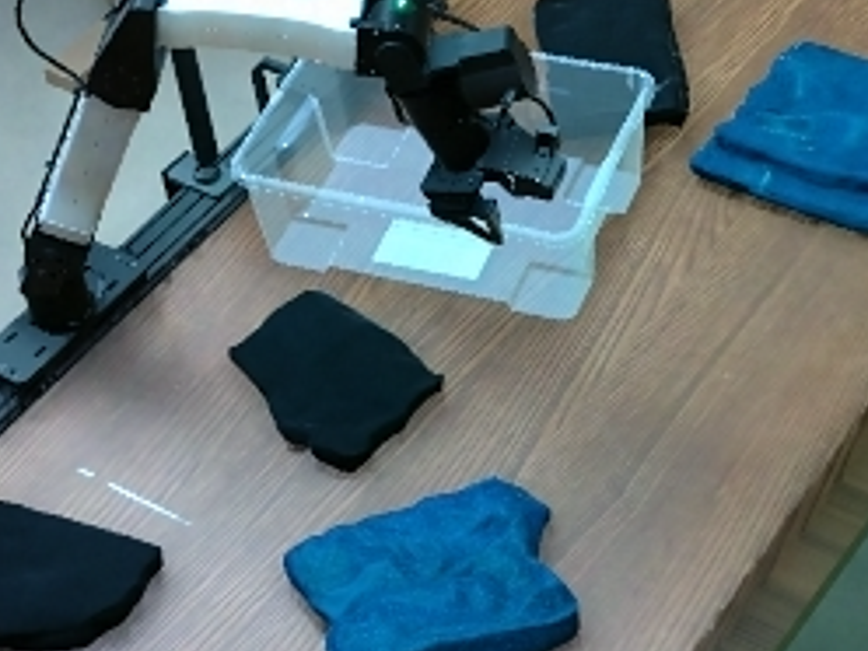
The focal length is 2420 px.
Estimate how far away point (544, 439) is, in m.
2.400
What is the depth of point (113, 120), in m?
2.268
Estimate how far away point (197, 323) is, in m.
2.535
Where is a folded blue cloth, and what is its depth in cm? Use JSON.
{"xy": [425, 603], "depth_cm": 221.0}
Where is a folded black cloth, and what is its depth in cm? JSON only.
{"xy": [313, 372], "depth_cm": 243.7}
